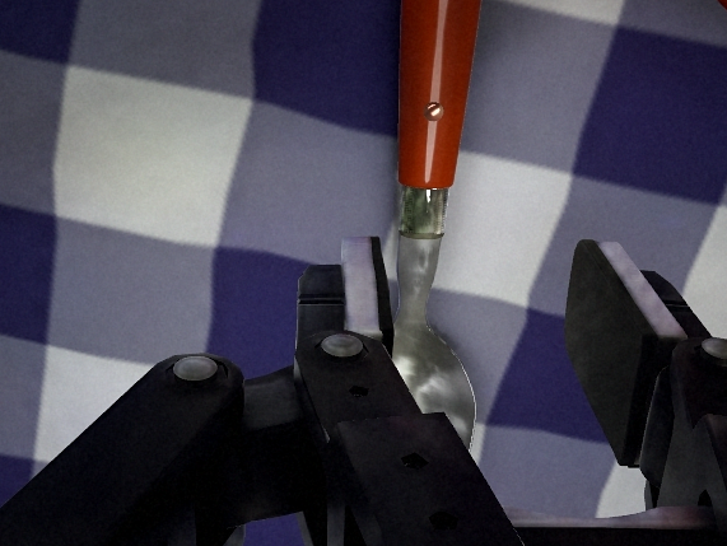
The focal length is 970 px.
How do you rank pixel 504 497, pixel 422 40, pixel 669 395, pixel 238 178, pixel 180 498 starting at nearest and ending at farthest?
pixel 180 498 → pixel 669 395 → pixel 422 40 → pixel 238 178 → pixel 504 497

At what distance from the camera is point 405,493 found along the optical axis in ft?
0.298

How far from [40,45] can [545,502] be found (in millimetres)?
200

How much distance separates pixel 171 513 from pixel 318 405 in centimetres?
2.1

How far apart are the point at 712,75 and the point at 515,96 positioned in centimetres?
5.1

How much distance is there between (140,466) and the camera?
0.327ft

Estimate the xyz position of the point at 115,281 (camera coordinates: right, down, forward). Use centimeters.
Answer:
(-6.9, 0.2, 26.6)

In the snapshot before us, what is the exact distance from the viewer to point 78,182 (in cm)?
25.4

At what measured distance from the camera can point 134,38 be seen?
0.782 ft

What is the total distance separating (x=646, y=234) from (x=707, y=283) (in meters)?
0.025

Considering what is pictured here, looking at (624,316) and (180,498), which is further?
(624,316)

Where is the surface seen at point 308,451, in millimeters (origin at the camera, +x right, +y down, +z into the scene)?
(-7, 22, 120)

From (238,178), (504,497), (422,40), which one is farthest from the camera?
(504,497)

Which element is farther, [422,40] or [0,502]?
[0,502]

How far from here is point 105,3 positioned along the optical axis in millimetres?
234

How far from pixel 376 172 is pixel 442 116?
0.026 meters

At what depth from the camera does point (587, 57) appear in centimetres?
24.5

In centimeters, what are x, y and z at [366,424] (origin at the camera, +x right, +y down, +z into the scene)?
(0.0, 1.6, 10.1)

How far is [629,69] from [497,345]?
0.085 meters

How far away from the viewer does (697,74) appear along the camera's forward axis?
0.813 feet

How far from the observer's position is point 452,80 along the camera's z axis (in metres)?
0.236

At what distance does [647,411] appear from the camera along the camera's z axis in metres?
0.138

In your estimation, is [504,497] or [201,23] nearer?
[201,23]
